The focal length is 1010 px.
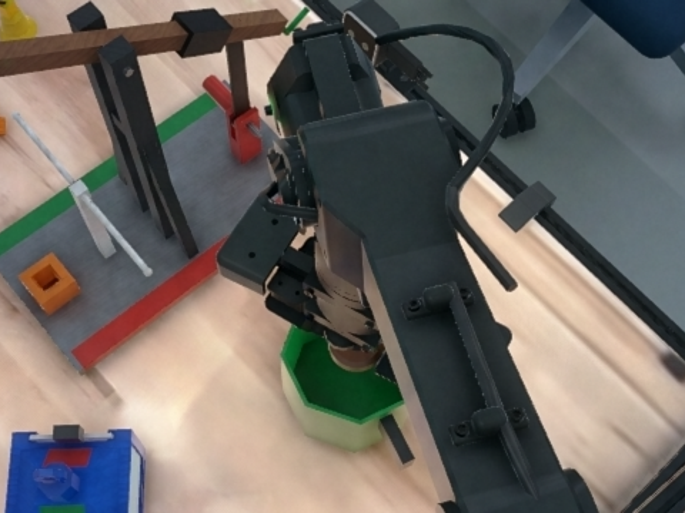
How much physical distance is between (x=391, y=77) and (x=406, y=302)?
56.9cm

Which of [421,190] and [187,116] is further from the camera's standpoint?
[187,116]

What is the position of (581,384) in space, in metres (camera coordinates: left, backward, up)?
(-0.195, -0.824, -0.104)

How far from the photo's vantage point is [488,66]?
1925mm

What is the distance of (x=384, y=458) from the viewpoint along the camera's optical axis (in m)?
0.796

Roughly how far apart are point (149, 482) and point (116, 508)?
0.257ft

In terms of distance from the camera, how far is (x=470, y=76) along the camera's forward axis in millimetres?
1915

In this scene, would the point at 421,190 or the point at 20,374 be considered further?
the point at 20,374

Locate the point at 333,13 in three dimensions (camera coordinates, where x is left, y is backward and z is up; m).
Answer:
(0.009, -0.957, 0.230)

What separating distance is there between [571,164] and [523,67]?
20.3cm

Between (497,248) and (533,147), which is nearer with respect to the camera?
(497,248)

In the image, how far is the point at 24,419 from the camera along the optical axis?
0.799 m

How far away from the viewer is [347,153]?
0.436 m

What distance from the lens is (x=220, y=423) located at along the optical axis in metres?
0.803

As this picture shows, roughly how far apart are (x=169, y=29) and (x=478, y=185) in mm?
338

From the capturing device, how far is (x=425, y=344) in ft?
1.246

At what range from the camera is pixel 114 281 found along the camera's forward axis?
0.831 metres
